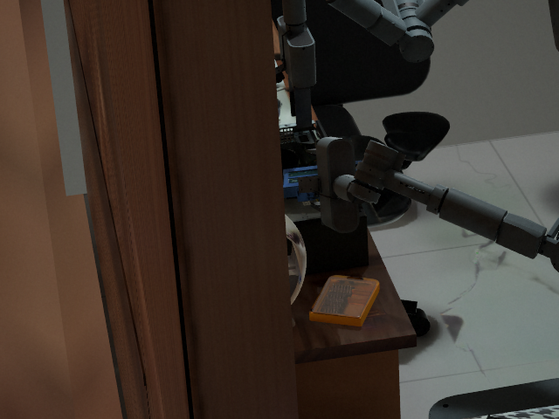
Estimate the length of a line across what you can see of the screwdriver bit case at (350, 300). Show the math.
Actual size: about 9.7 cm
Edge pixels: (317, 296), (372, 303)
Apparent size = sqrt((372 - 317)^2 + (303 - 296)^2) = 55 px
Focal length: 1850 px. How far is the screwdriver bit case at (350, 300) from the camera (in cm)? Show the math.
Distance from the camera = focal length * actual size / apparent size = 1850 * 9.7 / 55 = 326.3 cm
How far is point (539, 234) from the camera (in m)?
2.898
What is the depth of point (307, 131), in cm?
364.8
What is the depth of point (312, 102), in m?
4.687
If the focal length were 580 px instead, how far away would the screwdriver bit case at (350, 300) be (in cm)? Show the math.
Distance from the camera = focal length * actual size / apparent size = 580 * 9.7 / 55 = 102.3 cm
